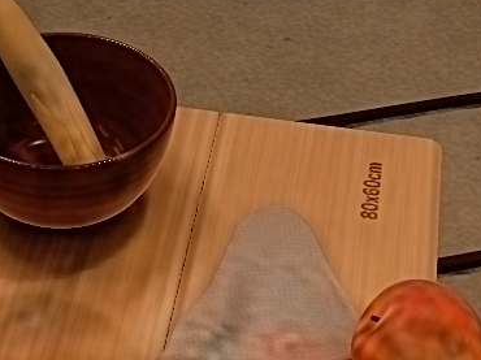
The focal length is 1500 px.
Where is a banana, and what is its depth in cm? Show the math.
Location: (65, 122)
Endpoints: (18, 87), (59, 63)
Span in pixels = √((59 - 18)² + (87 - 63)²) = 48 px
True span ≈ 3.0 cm
Distance from the camera = focal length × true span / span in pixels = 1500 × 3.0 / 48 = 93.8 cm
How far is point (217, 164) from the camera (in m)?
0.98
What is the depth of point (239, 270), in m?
0.89
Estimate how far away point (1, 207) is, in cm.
89.9
